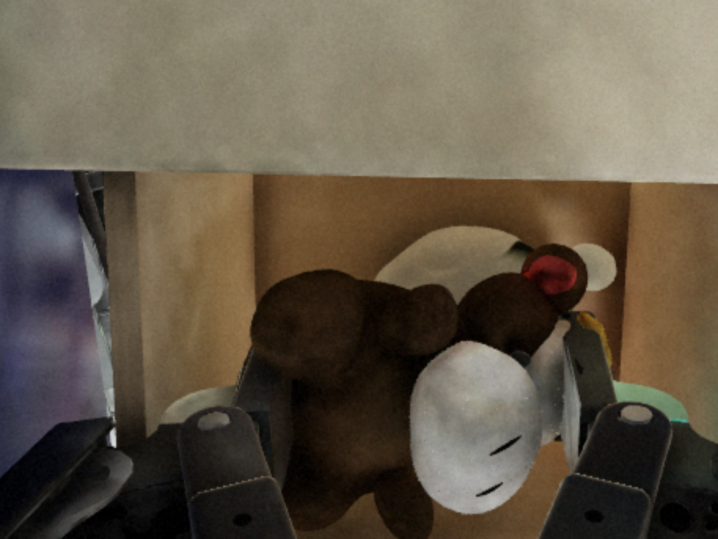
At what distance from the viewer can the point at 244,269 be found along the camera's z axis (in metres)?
0.227

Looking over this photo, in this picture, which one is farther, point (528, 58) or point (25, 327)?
point (25, 327)

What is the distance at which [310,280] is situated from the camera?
0.160 metres

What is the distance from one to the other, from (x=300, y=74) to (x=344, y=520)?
0.107 meters

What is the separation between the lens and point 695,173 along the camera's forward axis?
0.411ft

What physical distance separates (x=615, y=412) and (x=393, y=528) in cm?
5.5

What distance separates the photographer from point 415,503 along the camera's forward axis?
167mm

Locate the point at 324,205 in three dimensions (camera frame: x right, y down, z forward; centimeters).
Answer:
(-0.9, -1.7, 23.4)

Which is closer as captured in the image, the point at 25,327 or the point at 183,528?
the point at 183,528

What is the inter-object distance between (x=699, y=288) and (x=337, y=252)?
0.104 m

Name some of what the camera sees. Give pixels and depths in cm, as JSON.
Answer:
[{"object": "brown toy", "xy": [483, 410], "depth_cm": 15.2}]

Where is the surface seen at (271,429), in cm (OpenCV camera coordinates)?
(-1.5, 2.8, 15.0)

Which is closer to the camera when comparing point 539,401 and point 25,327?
point 539,401

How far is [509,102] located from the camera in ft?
0.414

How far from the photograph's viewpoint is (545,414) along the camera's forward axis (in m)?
0.163

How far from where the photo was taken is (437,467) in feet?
0.515

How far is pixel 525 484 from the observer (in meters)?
0.210
